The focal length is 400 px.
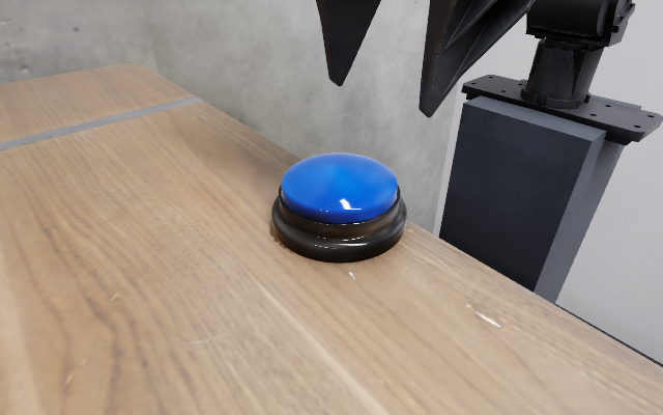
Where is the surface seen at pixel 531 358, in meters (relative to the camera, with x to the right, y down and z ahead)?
(0.091, 0.068, 0.181)

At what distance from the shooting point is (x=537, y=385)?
17.1 centimetres

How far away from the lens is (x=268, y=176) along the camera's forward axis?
32.0 centimetres

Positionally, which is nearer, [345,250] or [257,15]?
[345,250]

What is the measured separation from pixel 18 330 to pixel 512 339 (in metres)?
0.24

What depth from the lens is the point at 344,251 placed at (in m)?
0.23

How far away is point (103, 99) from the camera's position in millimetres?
475

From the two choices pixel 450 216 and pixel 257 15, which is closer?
pixel 450 216

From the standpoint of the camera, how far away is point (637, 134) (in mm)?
379

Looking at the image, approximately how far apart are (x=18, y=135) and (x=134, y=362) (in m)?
0.33

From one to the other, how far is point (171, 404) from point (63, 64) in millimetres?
576

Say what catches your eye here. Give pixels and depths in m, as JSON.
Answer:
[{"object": "blue button", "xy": [307, 205], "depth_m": 0.228}]

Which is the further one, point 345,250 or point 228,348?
point 345,250

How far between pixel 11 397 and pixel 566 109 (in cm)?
49.7

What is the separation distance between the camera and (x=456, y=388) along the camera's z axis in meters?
0.17

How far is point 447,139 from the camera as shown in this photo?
1299mm

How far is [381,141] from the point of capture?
1.09m

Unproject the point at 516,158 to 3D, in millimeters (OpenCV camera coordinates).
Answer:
(203, -54, 440)
